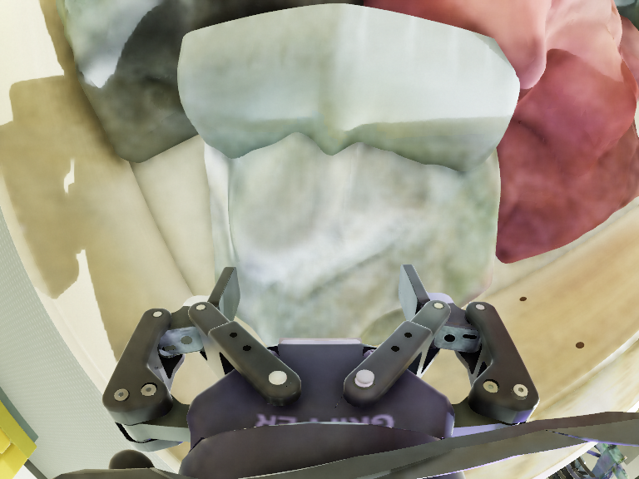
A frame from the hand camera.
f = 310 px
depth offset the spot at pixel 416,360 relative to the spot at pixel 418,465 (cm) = 7.8
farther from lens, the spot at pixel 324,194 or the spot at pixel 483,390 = spot at pixel 324,194
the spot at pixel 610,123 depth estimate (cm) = 13.5
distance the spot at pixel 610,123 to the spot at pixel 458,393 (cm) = 21.8
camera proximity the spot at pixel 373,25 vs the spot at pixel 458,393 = spot at pixel 373,25
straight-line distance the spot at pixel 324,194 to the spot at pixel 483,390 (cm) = 11.2
